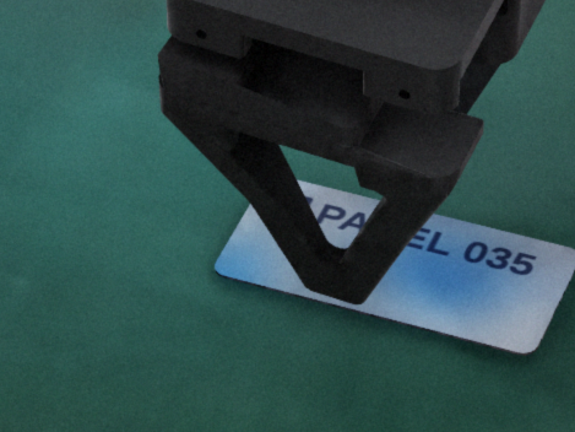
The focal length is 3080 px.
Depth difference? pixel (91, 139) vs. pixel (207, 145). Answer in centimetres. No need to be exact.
12 cm farther.

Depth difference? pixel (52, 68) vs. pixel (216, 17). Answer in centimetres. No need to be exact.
18 cm farther.

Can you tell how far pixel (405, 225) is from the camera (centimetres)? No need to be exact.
It's about 66 cm away.

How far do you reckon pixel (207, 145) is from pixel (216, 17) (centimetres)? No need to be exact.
Approximately 4 cm.

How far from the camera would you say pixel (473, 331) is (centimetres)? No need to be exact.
73 cm or so.

